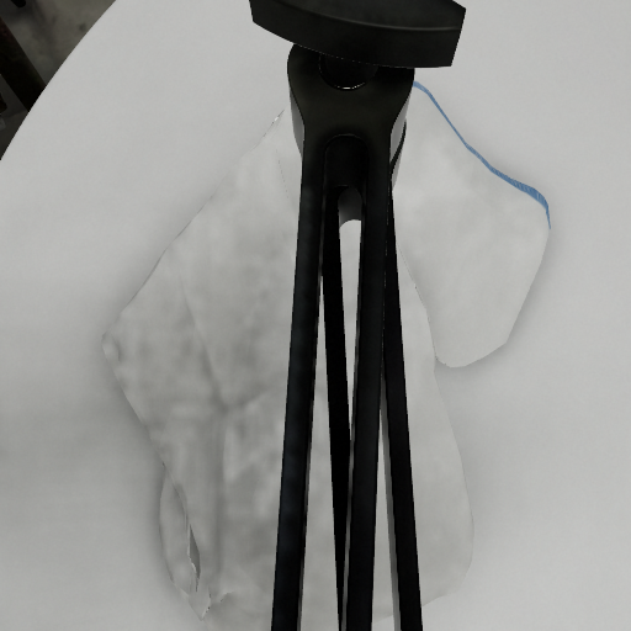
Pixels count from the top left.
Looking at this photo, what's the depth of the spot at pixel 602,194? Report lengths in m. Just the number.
0.390
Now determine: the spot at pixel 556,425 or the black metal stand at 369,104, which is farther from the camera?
spot at pixel 556,425
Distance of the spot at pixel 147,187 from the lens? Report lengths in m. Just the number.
0.399
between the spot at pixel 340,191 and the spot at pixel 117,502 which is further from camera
spot at pixel 117,502
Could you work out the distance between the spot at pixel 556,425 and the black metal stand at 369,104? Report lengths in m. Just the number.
0.270
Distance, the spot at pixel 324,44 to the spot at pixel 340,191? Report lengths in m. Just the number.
0.042
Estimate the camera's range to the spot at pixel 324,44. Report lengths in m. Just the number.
0.127
